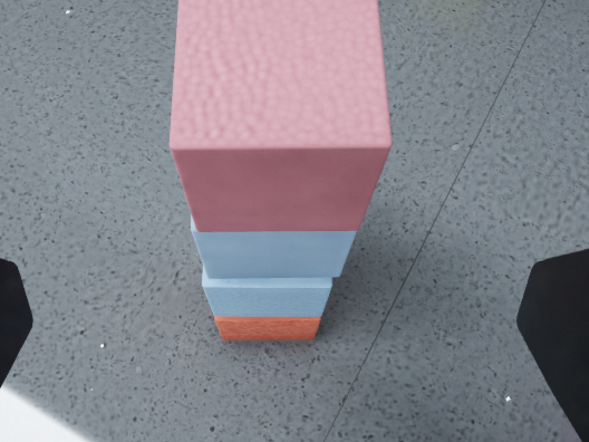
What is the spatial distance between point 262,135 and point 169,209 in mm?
241

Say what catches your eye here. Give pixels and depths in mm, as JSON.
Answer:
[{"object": "blue block", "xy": [303, 289], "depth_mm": 243}, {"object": "orange block", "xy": [292, 327], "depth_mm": 305}]

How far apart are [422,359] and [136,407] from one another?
16.8 centimetres

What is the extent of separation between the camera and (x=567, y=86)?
1.365ft

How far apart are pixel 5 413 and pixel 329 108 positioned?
281 millimetres

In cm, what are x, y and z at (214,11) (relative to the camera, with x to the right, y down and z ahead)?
(-2.1, -5.6, 15.3)

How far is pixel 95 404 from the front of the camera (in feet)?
1.05

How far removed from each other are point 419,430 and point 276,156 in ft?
0.77

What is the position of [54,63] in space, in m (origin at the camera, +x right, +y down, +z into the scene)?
(-0.174, -0.114, 0.409)

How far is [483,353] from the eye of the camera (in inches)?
13.37

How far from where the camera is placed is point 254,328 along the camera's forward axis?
1.003 ft

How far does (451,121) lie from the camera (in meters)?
0.40

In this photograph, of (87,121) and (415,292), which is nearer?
(415,292)

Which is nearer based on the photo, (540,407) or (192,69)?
(192,69)

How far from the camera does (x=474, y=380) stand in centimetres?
33.3

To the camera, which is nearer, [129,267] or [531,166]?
[129,267]

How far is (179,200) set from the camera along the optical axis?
0.37 metres

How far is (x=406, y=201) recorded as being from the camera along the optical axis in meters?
0.38
